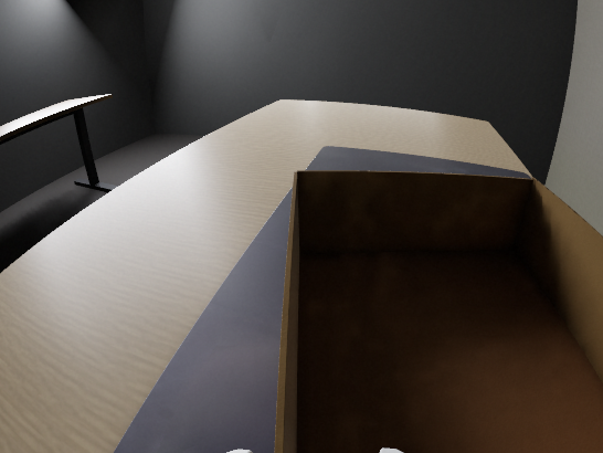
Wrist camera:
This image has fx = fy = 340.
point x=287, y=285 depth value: 16 cm
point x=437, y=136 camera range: 73 cm
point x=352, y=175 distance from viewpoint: 29 cm
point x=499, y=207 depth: 30 cm
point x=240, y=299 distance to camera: 28 cm
